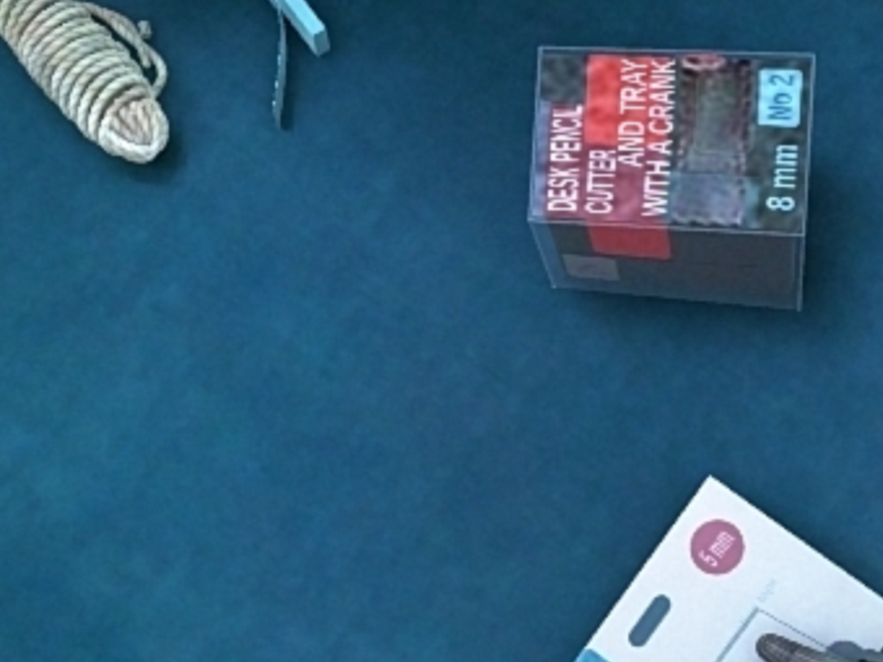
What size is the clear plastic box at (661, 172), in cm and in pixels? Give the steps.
Physical span ≈ 11.3 cm
Endpoints: (532, 165), (807, 181)
Span in the image = √((807 − 532)² + (181 − 165)²) = 275 px
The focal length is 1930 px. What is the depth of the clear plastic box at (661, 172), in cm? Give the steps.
Distance from the camera = focal length × physical span / span in the image = 1930 × 11.3 / 275 = 79.3 cm
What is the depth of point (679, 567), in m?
0.801
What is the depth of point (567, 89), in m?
0.814
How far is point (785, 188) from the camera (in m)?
0.790
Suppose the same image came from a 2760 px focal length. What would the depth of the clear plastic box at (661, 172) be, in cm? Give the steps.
Distance from the camera = focal length × physical span / span in the image = 2760 × 11.3 / 275 = 113.4 cm
